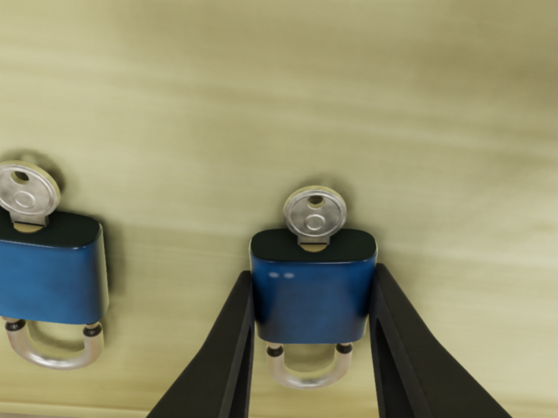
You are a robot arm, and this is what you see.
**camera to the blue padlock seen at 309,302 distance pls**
Roughly 0.123 m

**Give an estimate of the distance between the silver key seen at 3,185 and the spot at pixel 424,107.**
Roughly 0.102 m

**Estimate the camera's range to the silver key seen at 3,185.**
Roughly 0.109 m

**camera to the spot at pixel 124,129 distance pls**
Roughly 0.107 m

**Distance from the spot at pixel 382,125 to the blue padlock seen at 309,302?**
Roughly 0.052 m

